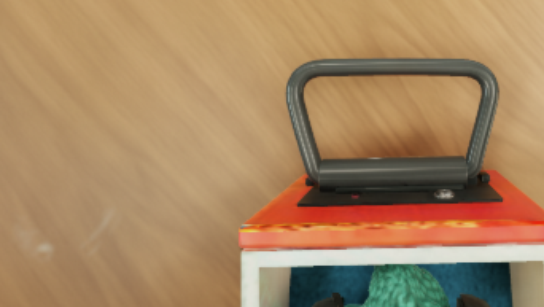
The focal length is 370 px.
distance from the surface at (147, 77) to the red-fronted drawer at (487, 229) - 213 millimetres.
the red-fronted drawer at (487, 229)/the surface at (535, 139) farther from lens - The surface at (535, 139).
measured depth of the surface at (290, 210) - 163 millimetres.
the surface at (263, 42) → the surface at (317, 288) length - 138 millimetres.
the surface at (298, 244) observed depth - 145 millimetres.
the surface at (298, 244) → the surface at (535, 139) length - 149 millimetres.
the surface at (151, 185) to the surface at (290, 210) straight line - 126 millimetres.
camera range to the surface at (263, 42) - 228 millimetres.
